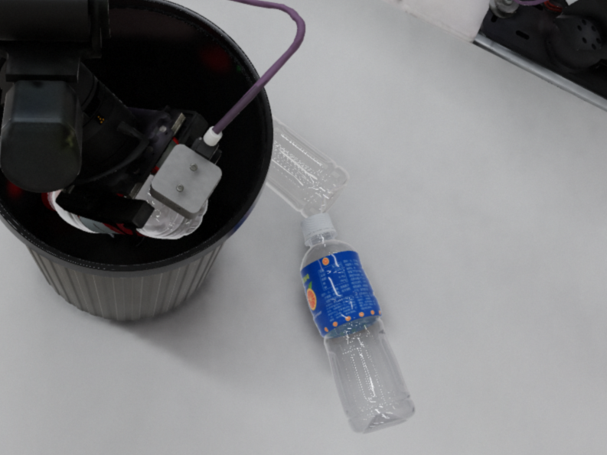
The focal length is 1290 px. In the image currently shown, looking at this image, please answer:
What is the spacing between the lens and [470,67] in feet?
4.525

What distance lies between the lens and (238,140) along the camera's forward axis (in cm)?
113.7

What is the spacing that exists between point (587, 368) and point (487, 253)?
0.150m

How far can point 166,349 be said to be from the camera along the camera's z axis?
1.248 metres

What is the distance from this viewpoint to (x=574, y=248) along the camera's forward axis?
1332 millimetres

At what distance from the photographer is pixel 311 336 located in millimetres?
1270

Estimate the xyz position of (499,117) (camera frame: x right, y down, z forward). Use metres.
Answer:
(0.207, -0.116, 1.366)

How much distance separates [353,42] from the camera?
137.1 cm

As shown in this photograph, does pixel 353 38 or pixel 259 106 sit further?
pixel 353 38

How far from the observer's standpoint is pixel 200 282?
4.062 ft

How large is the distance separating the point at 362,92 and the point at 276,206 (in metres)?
0.157

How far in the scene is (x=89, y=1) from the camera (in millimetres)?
911

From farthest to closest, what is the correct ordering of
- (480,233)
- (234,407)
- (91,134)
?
(480,233)
(234,407)
(91,134)

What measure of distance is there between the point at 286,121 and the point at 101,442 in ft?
1.232

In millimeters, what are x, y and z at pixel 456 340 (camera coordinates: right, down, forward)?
(152, 112, 1286)

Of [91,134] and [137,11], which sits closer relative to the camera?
[91,134]

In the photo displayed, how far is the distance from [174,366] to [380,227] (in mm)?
252
